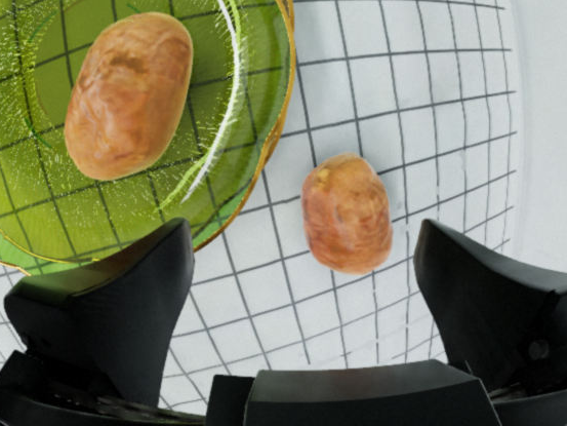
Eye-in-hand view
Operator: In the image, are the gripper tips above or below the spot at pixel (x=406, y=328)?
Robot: Above.
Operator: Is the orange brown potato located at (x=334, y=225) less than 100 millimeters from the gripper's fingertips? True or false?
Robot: True.
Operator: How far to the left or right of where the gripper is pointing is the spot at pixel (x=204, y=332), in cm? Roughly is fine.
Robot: Left 8 centimeters.
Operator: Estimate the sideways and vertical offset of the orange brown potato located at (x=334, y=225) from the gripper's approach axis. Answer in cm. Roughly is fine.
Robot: Right 2 centimeters; down 3 centimeters.
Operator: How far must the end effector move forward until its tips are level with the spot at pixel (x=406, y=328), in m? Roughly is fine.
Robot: About 0.13 meters.
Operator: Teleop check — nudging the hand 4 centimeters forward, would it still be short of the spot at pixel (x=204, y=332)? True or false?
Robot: True.
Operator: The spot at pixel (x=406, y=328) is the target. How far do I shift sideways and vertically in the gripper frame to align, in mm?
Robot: Right 123 millimeters; down 211 millimeters.
